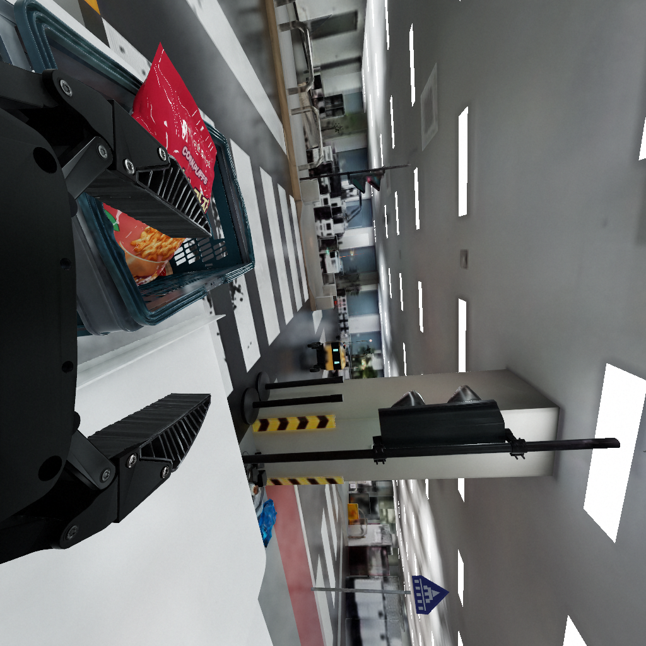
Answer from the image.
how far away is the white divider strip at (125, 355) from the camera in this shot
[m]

0.364

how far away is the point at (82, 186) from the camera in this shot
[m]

0.081

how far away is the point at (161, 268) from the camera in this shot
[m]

0.357

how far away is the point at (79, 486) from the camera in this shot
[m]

0.089

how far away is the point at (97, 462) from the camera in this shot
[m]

0.088

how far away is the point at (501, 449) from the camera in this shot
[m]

1.498

